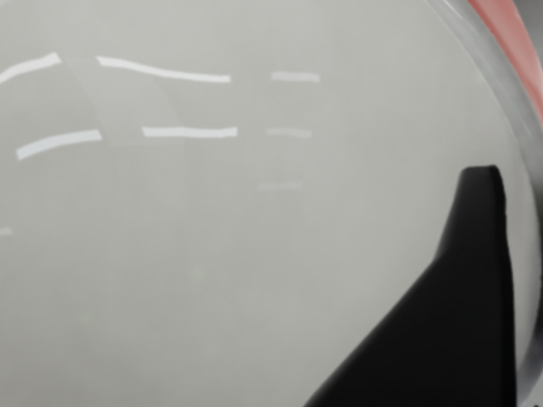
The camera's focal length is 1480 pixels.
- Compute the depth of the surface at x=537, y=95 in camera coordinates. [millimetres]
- 145 millimetres
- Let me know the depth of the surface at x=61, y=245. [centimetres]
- 22.0 centimetres
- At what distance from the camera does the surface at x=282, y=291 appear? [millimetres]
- 213 millimetres
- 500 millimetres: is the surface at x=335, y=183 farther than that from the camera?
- No
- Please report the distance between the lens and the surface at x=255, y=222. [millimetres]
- 216 millimetres
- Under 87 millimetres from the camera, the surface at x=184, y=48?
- No
